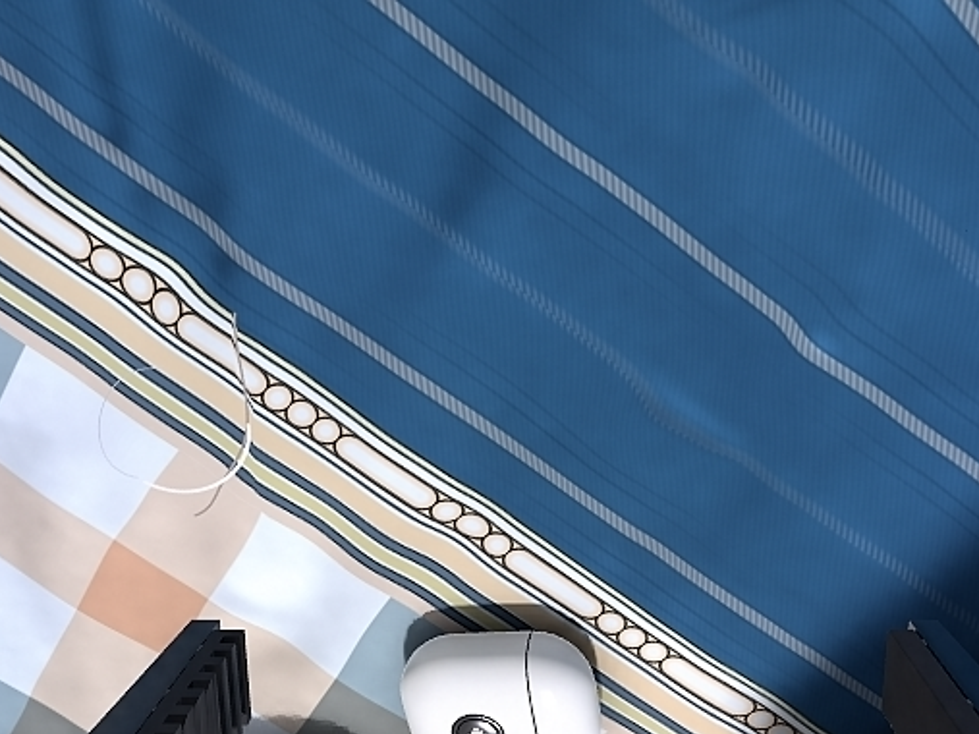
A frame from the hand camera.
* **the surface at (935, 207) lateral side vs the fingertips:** right
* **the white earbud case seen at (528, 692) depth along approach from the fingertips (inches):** 5.7
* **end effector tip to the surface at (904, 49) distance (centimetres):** 15.3
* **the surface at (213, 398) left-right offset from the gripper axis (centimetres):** 8.9 to the left
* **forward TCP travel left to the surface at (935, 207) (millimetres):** 117
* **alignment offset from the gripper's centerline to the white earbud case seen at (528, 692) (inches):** 0.4 to the left, 3.0 down
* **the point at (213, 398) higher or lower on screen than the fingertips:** higher
